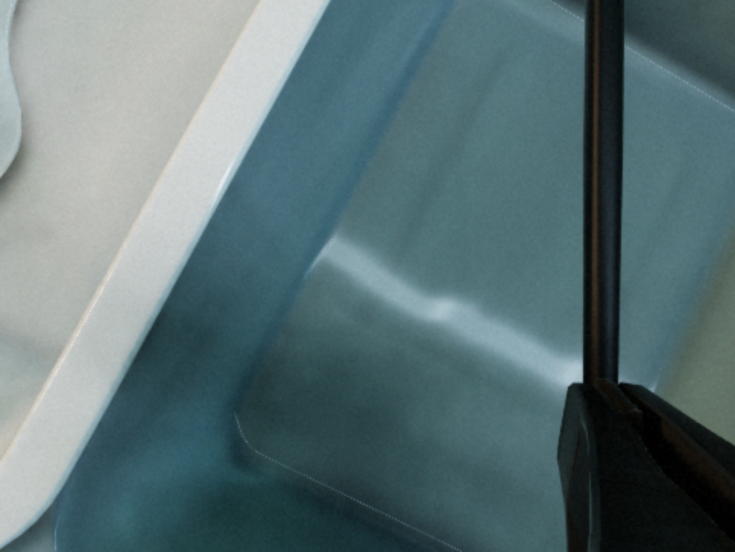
**Please determine whether point column 184, row 206 is closer to the camera than point column 445, row 542.
1. Yes
2. No**
1.

**Please determine whether point column 474, row 321 is closer to the camera than point column 603, row 453.
1. No
2. Yes**
1.

**Depth of point column 682, row 380 from the viewer?
1. 19.6 in
2. 9.1 in
3. 91.5 in
4. 42.3 in**
2.

**Report the point-to-point distance between point column 445, row 542 and point column 225, row 406.
1. 7.8 in
2. 4.2 in
3. 1.2 in
4. 2.2 in**
2.

**Give me the range from the camera to point column 413, row 105.
1. 4.8 in
2. 9.3 in
3. 2.5 in**
2.

**Determine the distance from point column 413, row 105 to point column 474, row 321.
1. 7.8 in
2. 16.0 in
3. 3.8 in
4. 32.9 in**
3.

**Quick one: depth of point column 225, row 406?
1. 60.5 in
2. 8.4 in
3. 16.2 in
4. 31.3 in**
2.

